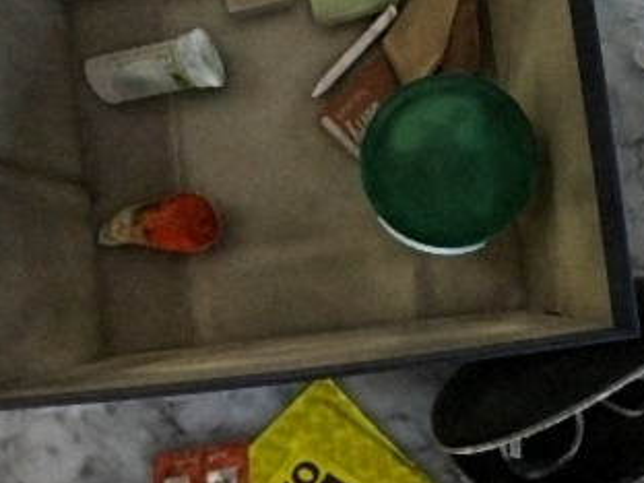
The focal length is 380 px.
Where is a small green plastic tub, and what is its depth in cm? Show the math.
Location: (455, 157)
Opposite edges: (384, 226), (511, 99)
Size in pixels = sqrt((511 - 384)**2 + (226 - 99)**2) = 180 px
True size ~ 8.9 cm
Depth = focal length * true size / size in pixels = 380 * 8.9 / 180 = 18.8 cm
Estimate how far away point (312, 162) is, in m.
0.263
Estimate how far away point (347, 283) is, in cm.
26.1
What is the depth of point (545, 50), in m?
0.180
